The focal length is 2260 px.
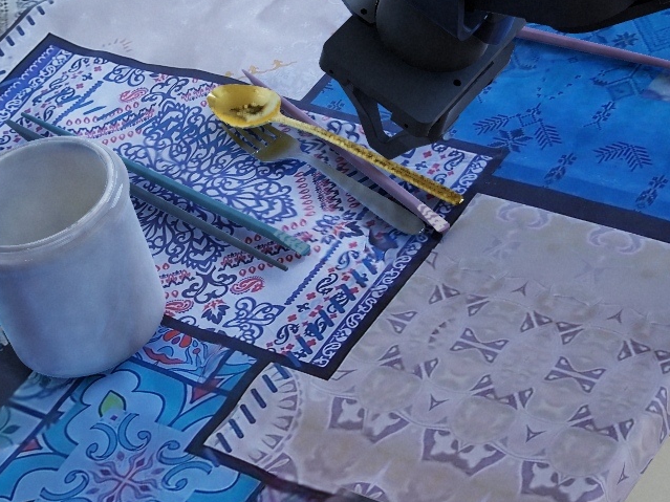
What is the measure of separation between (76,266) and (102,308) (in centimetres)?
3.3

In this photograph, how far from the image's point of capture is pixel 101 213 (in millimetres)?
1136

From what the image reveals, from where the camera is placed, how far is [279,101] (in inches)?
51.27

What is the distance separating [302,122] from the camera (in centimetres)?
129.9

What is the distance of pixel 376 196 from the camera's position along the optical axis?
123.5 centimetres

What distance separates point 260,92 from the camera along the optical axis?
51.70 inches

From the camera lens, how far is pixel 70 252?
1128mm

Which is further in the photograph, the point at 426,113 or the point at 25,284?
the point at 25,284

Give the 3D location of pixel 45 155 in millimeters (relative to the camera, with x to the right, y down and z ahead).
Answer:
(-153, -50, 1195)

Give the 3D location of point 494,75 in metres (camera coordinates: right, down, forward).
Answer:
(0.079, -0.087, 1.122)

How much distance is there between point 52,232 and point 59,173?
0.04 meters

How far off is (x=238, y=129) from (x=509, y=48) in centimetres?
23.4

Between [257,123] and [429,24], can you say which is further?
[257,123]

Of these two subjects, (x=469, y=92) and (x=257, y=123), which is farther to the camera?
(x=257, y=123)

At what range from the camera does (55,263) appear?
3.704 feet

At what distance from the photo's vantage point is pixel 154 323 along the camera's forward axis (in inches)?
47.11

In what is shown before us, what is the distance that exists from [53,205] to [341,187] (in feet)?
0.52
